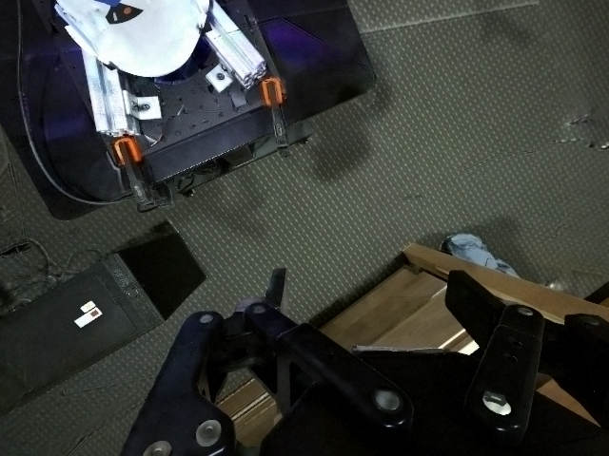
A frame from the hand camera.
The black box located at (112,311) lies at roughly 794 mm from the camera.
The point at (45,452) lies at roughly 1281 mm from the camera.
The point at (150,134) lies at roughly 477 mm from the camera.
The point at (413,40) lies at roughly 1239 mm from the camera.
The point at (180,315) lies at roughly 1271 mm from the camera.
